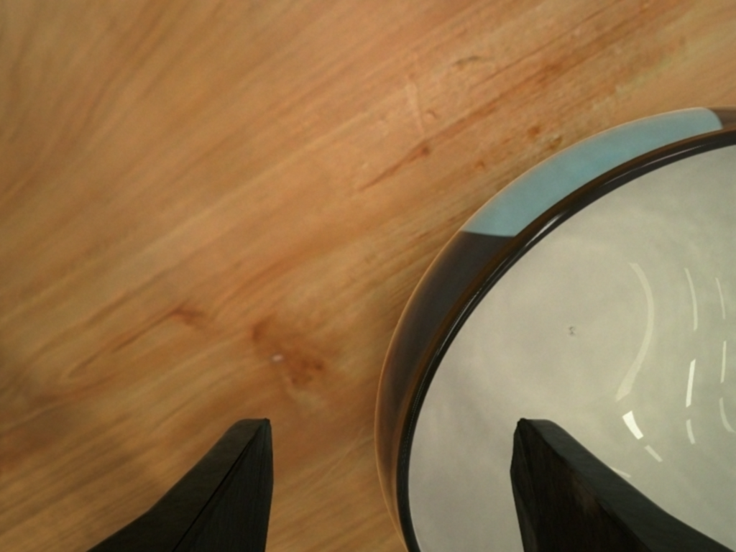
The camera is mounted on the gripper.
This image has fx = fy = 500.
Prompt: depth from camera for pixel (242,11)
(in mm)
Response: 113 mm

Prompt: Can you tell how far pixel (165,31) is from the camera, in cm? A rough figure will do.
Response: 11 cm

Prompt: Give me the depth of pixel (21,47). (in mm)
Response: 110 mm

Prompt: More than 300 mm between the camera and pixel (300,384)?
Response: no

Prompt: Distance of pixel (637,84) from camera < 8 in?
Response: yes

